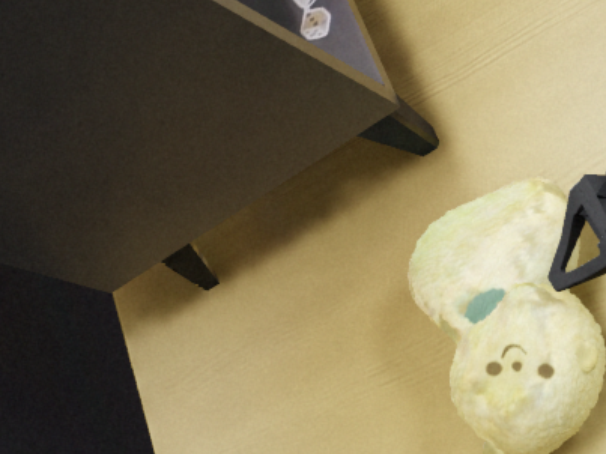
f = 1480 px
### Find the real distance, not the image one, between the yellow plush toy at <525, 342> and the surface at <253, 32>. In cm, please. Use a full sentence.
Taking depth into account, the yellow plush toy at <525, 342> and the surface at <253, 32> are 30.8 centimetres apart.

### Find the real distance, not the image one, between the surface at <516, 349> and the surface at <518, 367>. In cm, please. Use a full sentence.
Taking depth into account, the surface at <516, 349> and the surface at <518, 367> are 1.4 centimetres apart.

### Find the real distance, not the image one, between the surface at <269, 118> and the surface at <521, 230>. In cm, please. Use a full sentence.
Taking depth into account, the surface at <269, 118> and the surface at <521, 230> are 20.8 centimetres apart.

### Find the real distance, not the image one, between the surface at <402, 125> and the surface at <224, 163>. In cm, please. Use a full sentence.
Taking depth into account, the surface at <402, 125> and the surface at <224, 163> are 17.5 centimetres apart.

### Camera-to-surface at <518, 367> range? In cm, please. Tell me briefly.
The surface at <518, 367> sits 111.1 centimetres from the camera.

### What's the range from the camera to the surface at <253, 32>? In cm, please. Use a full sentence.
The estimated depth of the surface at <253, 32> from the camera is 101.8 centimetres.

